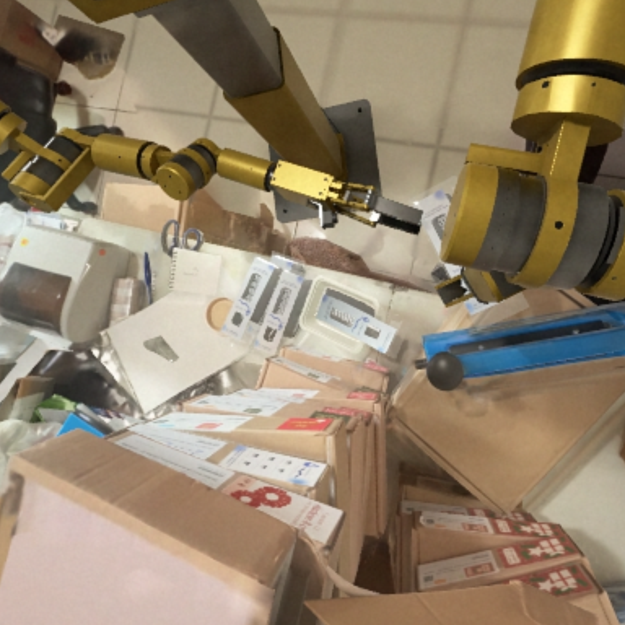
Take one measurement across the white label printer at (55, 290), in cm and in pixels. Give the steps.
Actual span ~ 23.8 cm
Edges: (42, 340), (71, 232)
Apparent span = sqrt((71 - 42)**2 + (340 - 232)**2) = 112 px
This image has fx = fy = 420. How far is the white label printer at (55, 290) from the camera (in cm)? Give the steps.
Distance from the camera = focal length * actual span / apparent span = 420 * 23.8 / 112 = 89.2 cm
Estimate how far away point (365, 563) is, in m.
0.77
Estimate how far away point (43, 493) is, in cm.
29.1
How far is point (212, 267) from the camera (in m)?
1.00
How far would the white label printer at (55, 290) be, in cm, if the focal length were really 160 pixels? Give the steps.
Distance from the camera = focal length * actual span / apparent span = 160 * 23.8 / 112 = 34.0 cm
